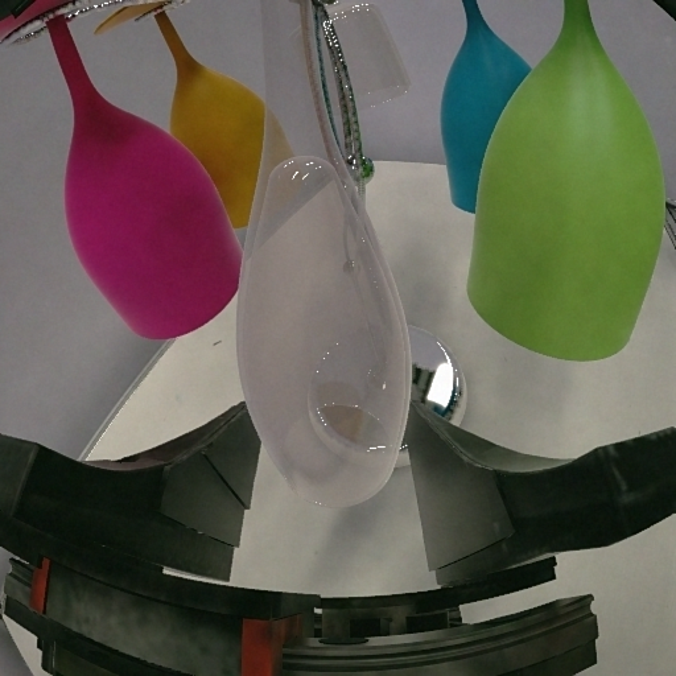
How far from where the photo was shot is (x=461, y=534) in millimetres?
73

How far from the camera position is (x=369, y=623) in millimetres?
73

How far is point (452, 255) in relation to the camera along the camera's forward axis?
1.412ft

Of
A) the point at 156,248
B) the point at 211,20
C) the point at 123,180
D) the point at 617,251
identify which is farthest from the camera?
the point at 211,20

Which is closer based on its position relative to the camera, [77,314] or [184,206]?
[184,206]

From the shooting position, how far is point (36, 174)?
0.22 metres

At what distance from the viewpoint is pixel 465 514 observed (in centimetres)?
7.2

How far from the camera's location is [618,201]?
67 millimetres

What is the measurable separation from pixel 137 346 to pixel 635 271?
0.50 metres

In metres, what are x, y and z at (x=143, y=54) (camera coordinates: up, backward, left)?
(0.355, -0.261, 0.244)

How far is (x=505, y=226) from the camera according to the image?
9.8 centimetres

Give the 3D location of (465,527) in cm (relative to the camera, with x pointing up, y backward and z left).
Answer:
(-4.8, -7.1, -3.2)

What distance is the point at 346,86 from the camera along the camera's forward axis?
90 millimetres

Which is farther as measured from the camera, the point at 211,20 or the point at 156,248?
the point at 211,20

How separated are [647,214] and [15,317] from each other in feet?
1.56

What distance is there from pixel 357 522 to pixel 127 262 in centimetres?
24.1

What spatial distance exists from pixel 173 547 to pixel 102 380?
40.0 cm
